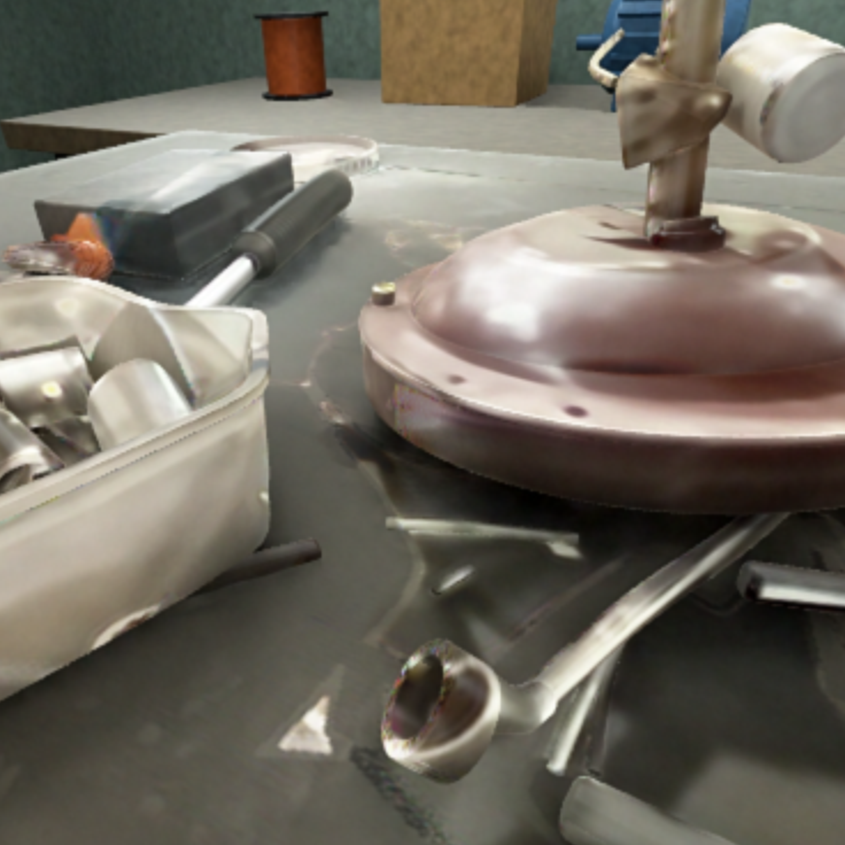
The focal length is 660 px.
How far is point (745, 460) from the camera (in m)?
0.149
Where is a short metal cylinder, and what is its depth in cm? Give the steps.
Location: (28, 380)
Opposite edges: (38, 353), (52, 422)
Span in pixels = √((52 − 38)² + (422 − 353)²) = 70 px
Actual span ≈ 2.3 cm
Distance = focal length × actual span / span in pixels = 660 × 2.3 / 70 = 21.7 cm
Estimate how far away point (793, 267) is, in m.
0.190
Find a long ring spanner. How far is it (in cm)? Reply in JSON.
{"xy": [419, 724], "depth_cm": 11.9}
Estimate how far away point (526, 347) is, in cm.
18.9
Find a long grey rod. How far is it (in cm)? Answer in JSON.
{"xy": [609, 820], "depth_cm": 11.3}
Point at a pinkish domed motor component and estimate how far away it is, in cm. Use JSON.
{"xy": [595, 396], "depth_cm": 16.7}
